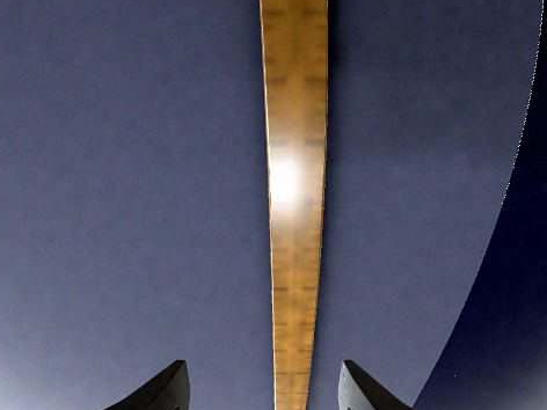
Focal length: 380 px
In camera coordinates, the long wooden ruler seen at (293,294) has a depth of 18.5cm.
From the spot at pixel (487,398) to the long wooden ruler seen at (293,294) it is 23.3cm.
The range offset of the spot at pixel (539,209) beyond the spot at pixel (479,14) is 4.5cm.
